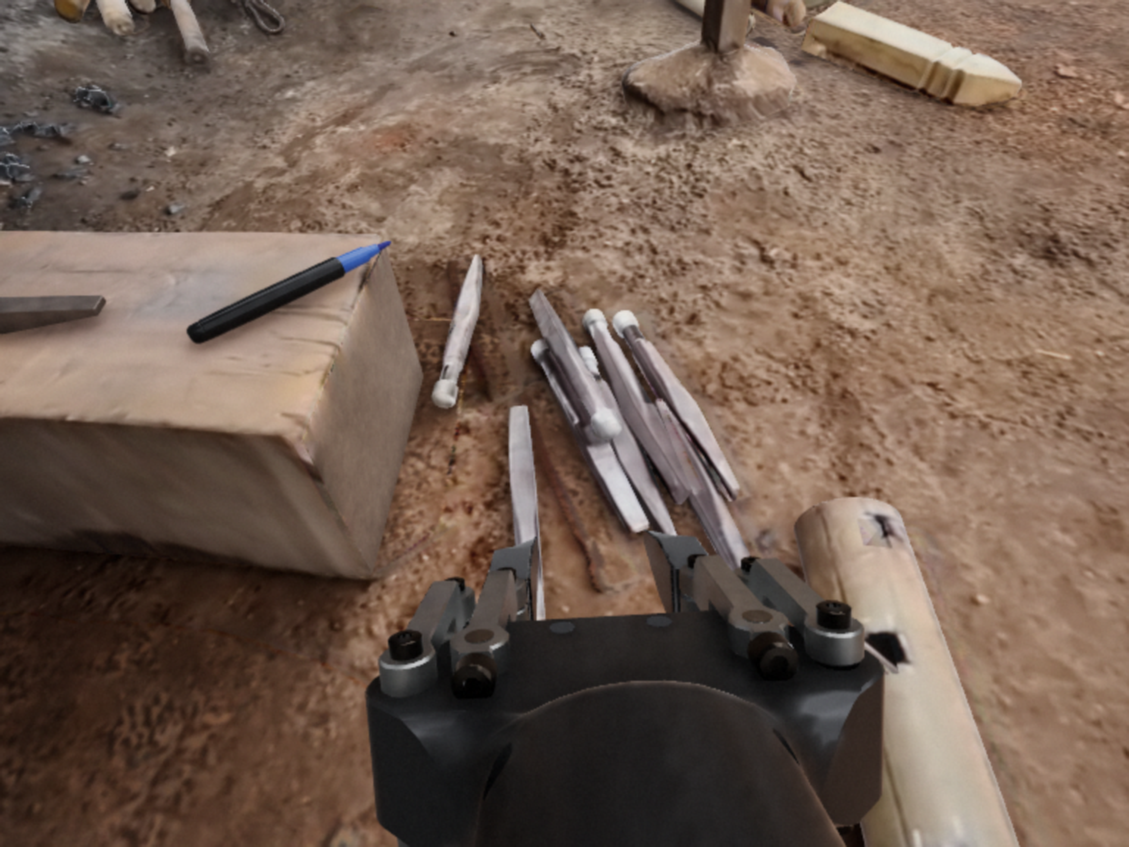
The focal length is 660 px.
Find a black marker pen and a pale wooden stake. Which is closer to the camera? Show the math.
Black marker pen: at (325, 269), depth ~ 41.8 cm
Pale wooden stake: at (891, 53), depth ~ 90.3 cm
Comparison: 41.8 < 90.3
Answer: black marker pen
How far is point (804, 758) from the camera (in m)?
0.10
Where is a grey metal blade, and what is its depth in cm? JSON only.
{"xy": [541, 309], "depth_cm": 60.0}
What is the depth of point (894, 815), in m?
0.29
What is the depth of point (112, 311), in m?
0.42
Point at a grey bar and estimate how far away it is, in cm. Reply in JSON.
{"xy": [21, 315], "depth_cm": 40.1}
